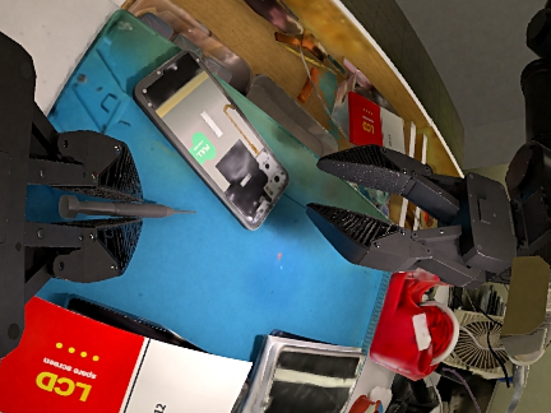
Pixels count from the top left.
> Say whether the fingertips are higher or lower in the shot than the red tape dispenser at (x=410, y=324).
higher
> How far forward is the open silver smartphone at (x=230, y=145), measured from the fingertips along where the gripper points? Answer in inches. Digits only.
2.7
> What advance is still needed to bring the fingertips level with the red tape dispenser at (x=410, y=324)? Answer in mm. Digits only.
212
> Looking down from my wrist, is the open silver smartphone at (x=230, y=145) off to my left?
no
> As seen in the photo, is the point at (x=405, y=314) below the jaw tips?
yes
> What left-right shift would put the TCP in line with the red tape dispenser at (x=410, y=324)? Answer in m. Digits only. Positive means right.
0.269
